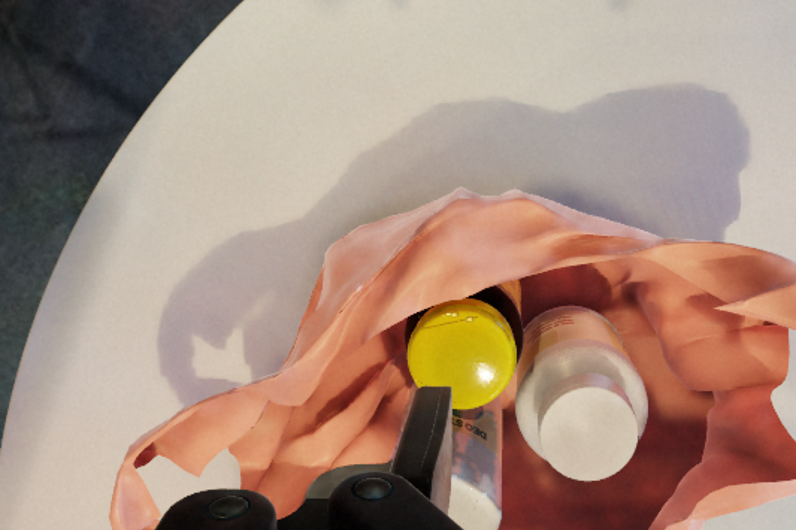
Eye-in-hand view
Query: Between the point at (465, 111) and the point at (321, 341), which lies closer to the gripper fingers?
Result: the point at (321, 341)
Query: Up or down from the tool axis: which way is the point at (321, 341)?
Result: down
